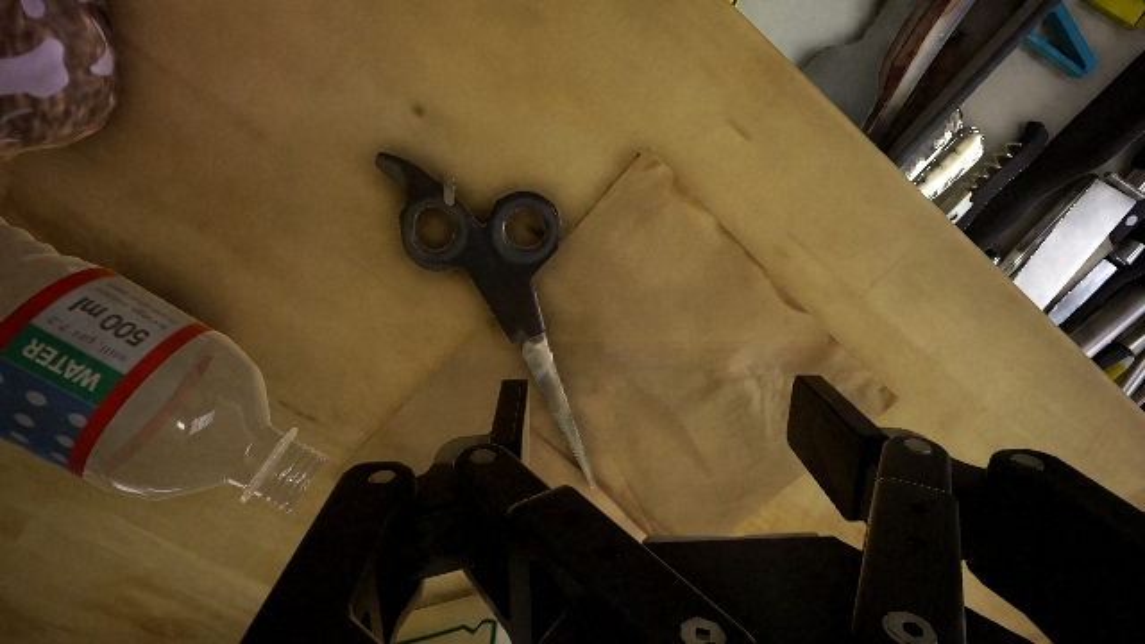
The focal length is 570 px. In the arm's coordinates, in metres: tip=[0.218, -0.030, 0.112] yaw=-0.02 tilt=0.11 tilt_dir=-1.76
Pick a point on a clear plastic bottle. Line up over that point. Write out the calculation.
Clear plastic bottle: at (172, 378)
Where the gripper would land: (626, 298)
Gap right in the picture: about -0.158 m
Gap up in the picture: about -0.009 m
Picture right, in the arm's axes = (cos(yaw), sin(yaw)) = (cos(-0.02), sin(-0.02)) = (1.000, -0.020)
Picture up, in the arm's axes = (-sin(yaw), cos(yaw)) = (0.020, 1.000)
Move = gap right * picture right + gap up * picture up = -0.158 * (1.000, -0.020) + (-0.009) * (0.020, 1.000) = (-0.158, -0.006) m
New position = tip + move = (0.218, -0.030) + (-0.158, -0.006) = (0.060, -0.036) m
Length of the move = sqrt((-0.158)^2 + (-0.006)^2) = 0.158 m
Already lined up (within 0.02 m)? 0.158 >= 0.02, so no
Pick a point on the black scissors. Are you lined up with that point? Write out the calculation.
Black scissors: at (512, 288)
Where the gripper would land: (626, 298)
Gap right in the picture: about -0.046 m
Gap up in the picture: about 0.006 m
Picture right, in the arm's axes = (cos(yaw), sin(yaw)) = (cos(-0.02), sin(-0.02)) = (1.000, -0.020)
Picture up, in the arm's axes = (-sin(yaw), cos(yaw)) = (0.020, 1.000)
Move = gap right * picture right + gap up * picture up = -0.046 * (1.000, -0.020) + 0.006 * (0.020, 1.000) = (-0.046, 0.007) m
New position = tip + move = (0.218, -0.030) + (-0.046, 0.007) = (0.172, -0.023) m
Length of the move = sqrt((-0.046)^2 + 0.007^2) = 0.047 m
Lined up (within 0.02 m)? 0.047 >= 0.02, so no
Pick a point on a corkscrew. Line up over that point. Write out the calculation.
Corkscrew: at (979, 194)
Where the gripper would land: (626, 298)
Gap right in the picture: about 0.268 m
Gap up in the picture: about 0.005 m
Picture right, in the arm's axes = (cos(yaw), sin(yaw)) = (cos(-0.02), sin(-0.02)) = (1.000, -0.020)
Picture up, in the arm's axes = (-sin(yaw), cos(yaw)) = (0.020, 1.000)
Move = gap right * picture right + gap up * picture up = 0.268 * (1.000, -0.020) + 0.005 * (0.020, 1.000) = (0.268, 0.000) m
New position = tip + move = (0.218, -0.030) + (0.268, 0.000) = (0.486, -0.030) m
Length of the move = sqrt(0.268^2 + 0.000^2) = 0.268 m
Already lined up (within 0.02 m)? 0.268 >= 0.02, so no
